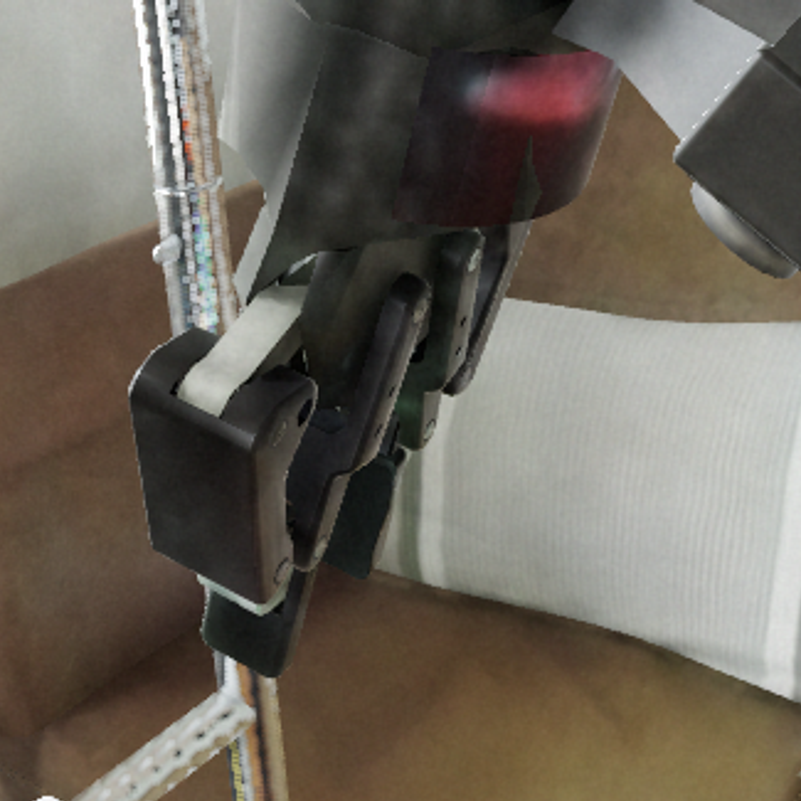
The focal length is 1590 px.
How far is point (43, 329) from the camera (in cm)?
139.1
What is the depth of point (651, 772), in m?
1.206
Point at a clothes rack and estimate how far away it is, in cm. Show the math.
Location: (195, 220)
Endpoints: (153, 170), (221, 162)
Apparent span = √((221 - 153)² + (170 - 162)²) = 68 px
Physical span ≈ 2.4 cm
Distance from the camera = focal length · physical span / apparent span = 1590 · 2.4 / 68 = 56.1 cm
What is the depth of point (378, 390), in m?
0.312
